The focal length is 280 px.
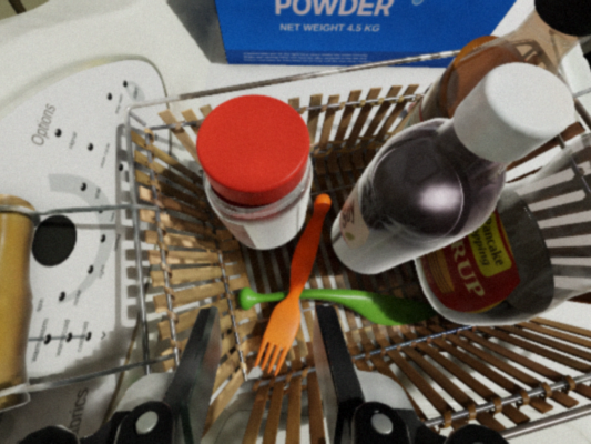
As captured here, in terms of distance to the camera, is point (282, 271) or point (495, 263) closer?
point (495, 263)

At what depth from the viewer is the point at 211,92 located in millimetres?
205

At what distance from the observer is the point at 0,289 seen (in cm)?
12.7

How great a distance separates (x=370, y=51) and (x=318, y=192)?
0.178 meters

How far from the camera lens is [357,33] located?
12.09 inches

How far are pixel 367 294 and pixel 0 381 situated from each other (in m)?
0.237

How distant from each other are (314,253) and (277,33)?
0.238 metres

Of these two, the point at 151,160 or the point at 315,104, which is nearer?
the point at 151,160

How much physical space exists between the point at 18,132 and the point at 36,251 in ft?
0.235

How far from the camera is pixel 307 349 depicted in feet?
0.797

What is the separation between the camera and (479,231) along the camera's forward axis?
186mm

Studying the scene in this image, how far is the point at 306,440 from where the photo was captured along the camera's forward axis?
219mm

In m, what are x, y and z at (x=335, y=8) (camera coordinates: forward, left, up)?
(0.280, -0.037, 0.208)

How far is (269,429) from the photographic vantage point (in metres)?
0.180

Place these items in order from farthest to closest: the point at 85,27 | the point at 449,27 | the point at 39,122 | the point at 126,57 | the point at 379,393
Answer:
the point at 449,27, the point at 126,57, the point at 85,27, the point at 39,122, the point at 379,393

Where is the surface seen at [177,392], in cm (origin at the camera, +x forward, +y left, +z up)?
(6.9, 3.0, -4.3)

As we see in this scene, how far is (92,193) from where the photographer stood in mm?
194
